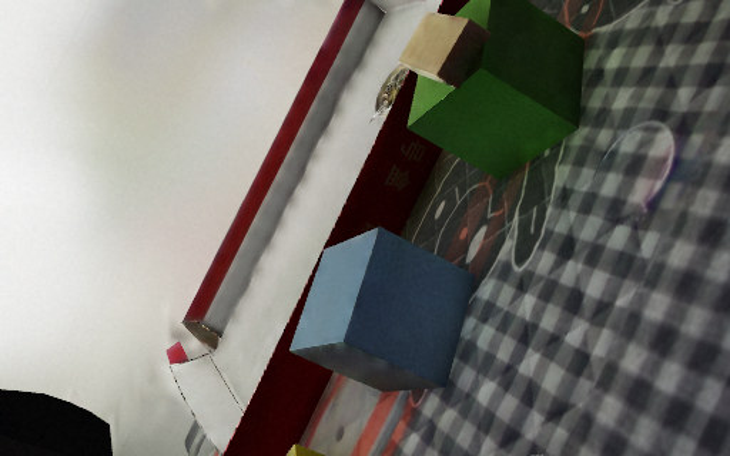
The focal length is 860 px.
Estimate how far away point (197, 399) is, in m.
0.637
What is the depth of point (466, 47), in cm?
39.4
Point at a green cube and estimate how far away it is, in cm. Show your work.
Location: (543, 81)
Edge pixels: (462, 159), (550, 17)
Span in pixels = sqrt((550 - 462)**2 + (159 - 17)**2) = 167 px
True span ~ 8.3 cm
Depth = focal length * true span / span in pixels = 860 * 8.3 / 167 = 42.7 cm
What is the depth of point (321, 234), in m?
0.642
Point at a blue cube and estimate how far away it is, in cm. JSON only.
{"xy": [369, 292], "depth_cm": 40.0}
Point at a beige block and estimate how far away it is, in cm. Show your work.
Location: (448, 60)
Edge pixels: (427, 77), (461, 17)
Span in pixels = sqrt((461 - 427)**2 + (77 - 17)**2) = 69 px
True span ~ 3.2 cm
Depth = focal length * true span / span in pixels = 860 * 3.2 / 69 = 39.9 cm
